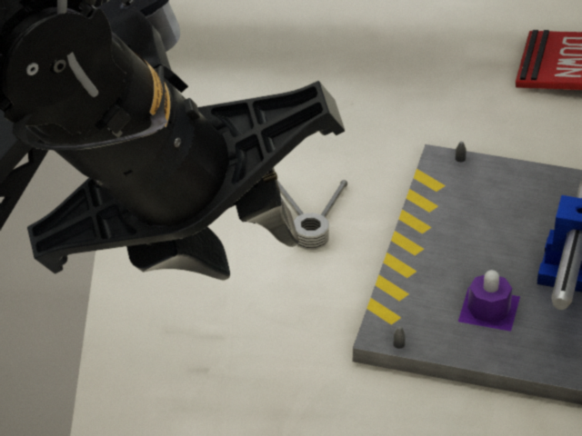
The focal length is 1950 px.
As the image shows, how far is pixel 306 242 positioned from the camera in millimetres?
1237

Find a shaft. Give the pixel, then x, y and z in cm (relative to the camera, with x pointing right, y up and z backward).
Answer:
(570, 279), at (16.4, -3.6, -114.0)

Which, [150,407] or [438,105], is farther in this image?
[438,105]

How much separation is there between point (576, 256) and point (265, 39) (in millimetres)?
362

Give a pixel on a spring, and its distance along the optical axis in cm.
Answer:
(309, 232), 123.5 cm

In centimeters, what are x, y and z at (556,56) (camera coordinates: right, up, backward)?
(19.0, 11.5, -139.1)

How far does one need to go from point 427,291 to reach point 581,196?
0.366 ft

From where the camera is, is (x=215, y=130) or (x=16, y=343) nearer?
(x=215, y=130)

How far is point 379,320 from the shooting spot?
117.3 cm

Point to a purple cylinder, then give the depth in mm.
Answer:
[487, 290], 1166 mm

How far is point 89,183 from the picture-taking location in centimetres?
95.5

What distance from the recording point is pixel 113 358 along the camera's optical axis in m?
1.165

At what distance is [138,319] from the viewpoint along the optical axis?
1.191 metres

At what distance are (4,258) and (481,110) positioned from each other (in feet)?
3.733

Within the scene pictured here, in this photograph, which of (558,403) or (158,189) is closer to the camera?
(158,189)

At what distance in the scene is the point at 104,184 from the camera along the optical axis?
0.893 meters

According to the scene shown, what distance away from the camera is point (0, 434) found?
7.056ft

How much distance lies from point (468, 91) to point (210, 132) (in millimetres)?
492

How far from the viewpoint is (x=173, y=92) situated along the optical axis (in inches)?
34.91

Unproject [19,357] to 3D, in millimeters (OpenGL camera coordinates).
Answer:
(-313, -161, -2245)
